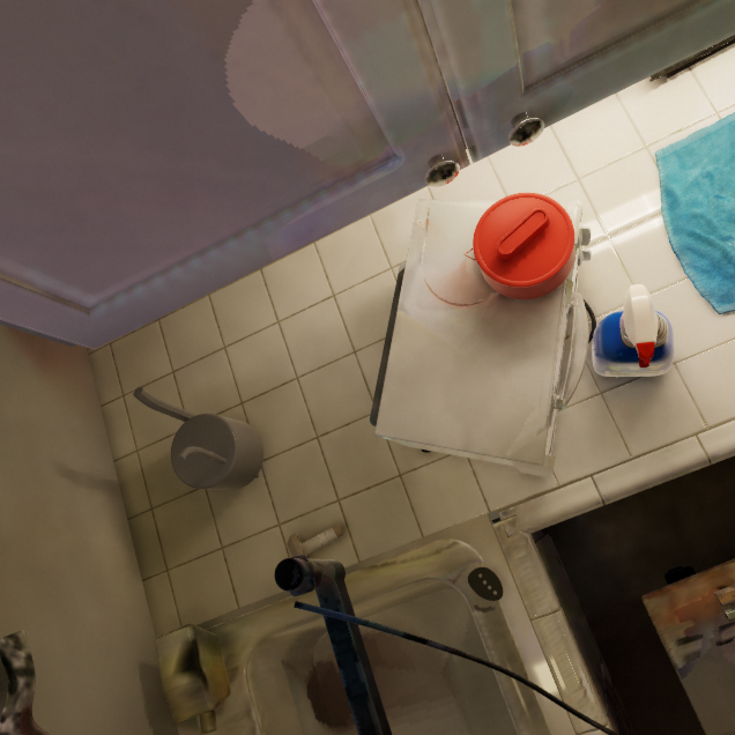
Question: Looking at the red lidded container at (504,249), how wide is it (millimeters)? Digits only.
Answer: 122

